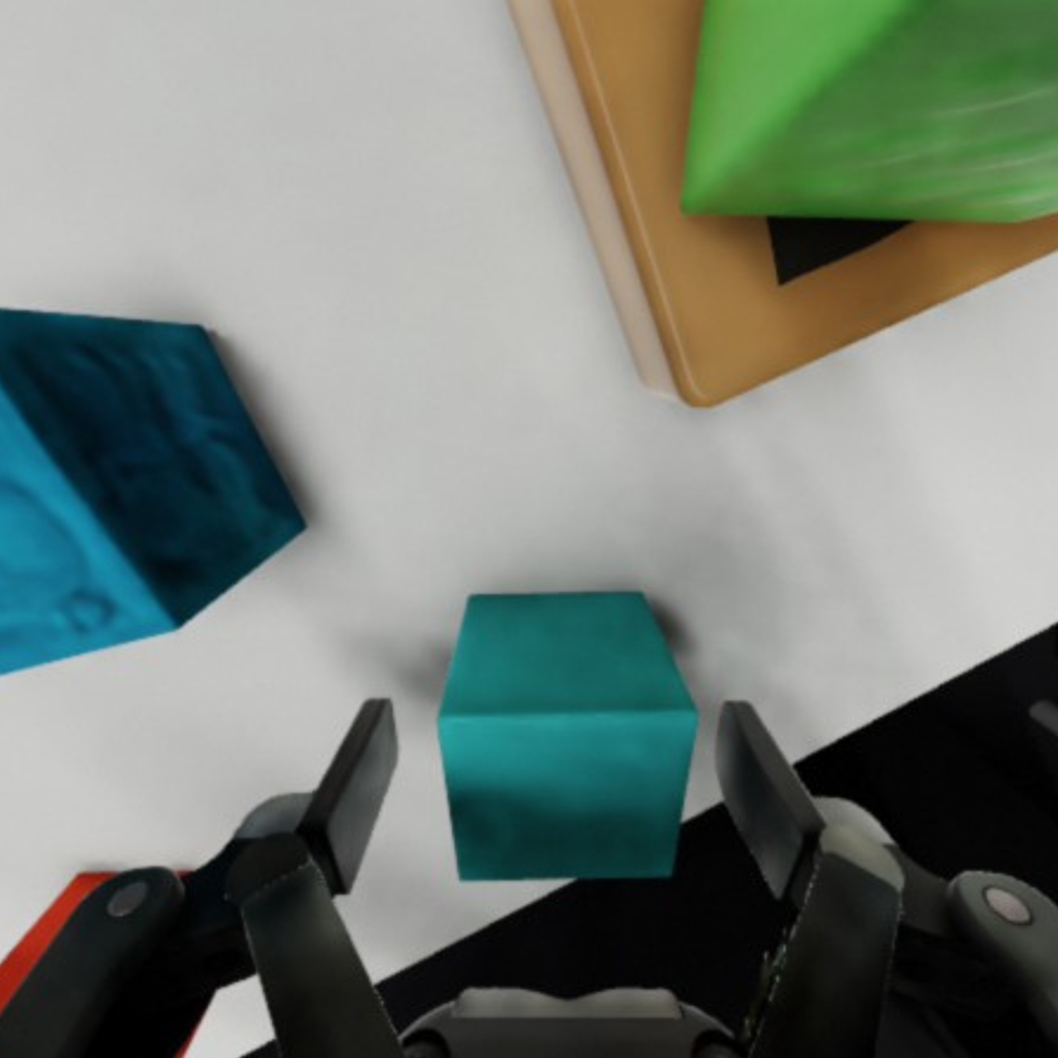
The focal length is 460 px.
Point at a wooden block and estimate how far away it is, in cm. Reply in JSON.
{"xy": [687, 325], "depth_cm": 7.9}
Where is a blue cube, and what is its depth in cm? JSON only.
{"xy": [15, 472], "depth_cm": 7.0}
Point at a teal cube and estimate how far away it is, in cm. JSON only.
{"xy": [566, 730], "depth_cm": 9.5}
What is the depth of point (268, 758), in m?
0.171
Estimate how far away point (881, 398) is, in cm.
12.1
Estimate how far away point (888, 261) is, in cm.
7.6
